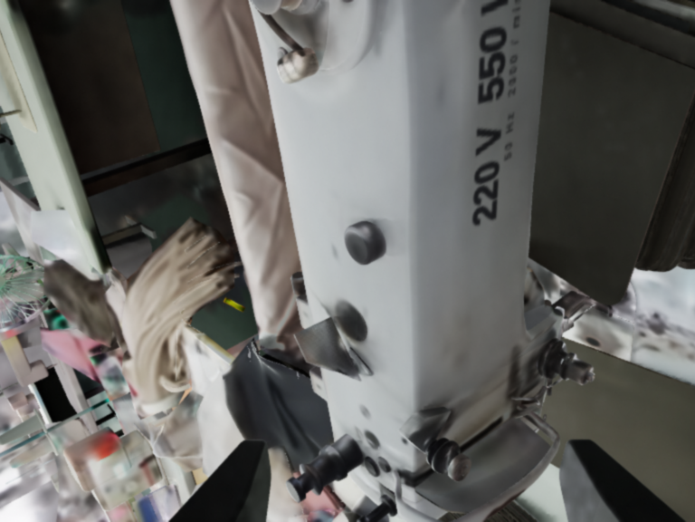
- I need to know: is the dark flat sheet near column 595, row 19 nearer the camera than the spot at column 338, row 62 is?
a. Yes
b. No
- b
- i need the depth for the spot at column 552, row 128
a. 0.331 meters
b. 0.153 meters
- a
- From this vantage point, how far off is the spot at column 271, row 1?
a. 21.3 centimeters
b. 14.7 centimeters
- a
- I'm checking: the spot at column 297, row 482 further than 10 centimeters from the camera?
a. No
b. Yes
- b
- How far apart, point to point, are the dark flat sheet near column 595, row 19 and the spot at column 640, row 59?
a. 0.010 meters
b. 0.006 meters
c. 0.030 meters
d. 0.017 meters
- c
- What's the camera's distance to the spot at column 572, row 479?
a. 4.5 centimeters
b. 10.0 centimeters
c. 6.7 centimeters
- b
